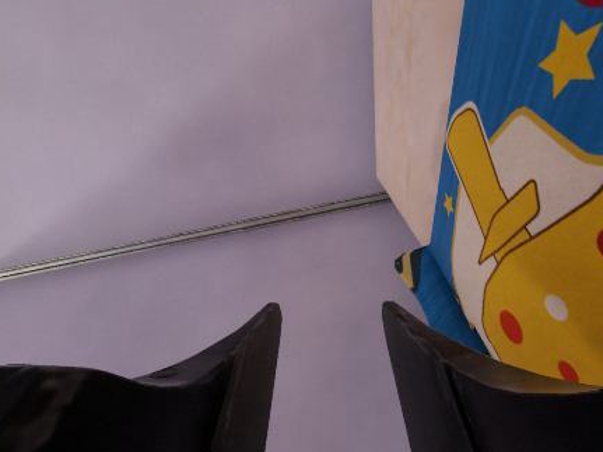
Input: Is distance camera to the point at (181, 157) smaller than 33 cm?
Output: No.
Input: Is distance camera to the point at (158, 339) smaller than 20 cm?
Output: No.
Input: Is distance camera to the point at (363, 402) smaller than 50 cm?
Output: Yes.
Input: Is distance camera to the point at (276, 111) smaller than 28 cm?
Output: No.
